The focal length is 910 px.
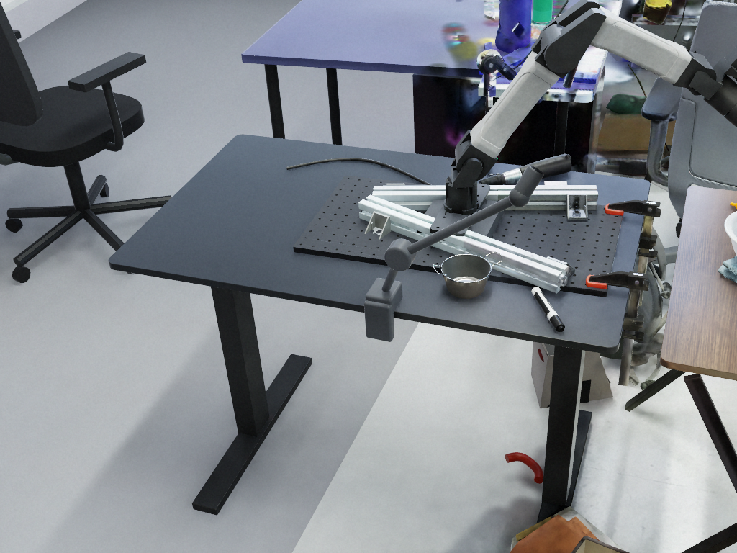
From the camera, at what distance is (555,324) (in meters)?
1.55

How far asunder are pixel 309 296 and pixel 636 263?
1.13 m

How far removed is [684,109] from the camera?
95.61 inches

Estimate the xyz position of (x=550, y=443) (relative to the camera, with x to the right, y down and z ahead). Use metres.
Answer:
(0.405, 0.371, 2.019)

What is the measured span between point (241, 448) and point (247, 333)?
1.083 feet

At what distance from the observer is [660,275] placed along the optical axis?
8.838 feet

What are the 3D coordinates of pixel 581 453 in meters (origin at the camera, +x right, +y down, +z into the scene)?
(0.529, 0.442, 2.254)

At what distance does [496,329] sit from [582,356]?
396 millimetres

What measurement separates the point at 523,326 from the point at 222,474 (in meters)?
1.02

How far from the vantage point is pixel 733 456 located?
5.183 feet

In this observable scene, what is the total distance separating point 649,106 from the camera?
8.196ft

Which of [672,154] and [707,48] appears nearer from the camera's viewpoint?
[707,48]

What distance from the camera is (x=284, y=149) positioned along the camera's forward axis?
2.18m

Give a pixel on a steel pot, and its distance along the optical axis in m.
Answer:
[463, 272], 1.691 m

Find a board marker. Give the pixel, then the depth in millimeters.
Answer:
(550, 313), 1568 millimeters

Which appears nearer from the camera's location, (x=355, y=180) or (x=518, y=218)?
(x=518, y=218)

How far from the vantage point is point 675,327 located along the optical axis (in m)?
1.59

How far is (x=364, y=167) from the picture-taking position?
6.838 ft

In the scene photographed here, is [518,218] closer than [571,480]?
Yes
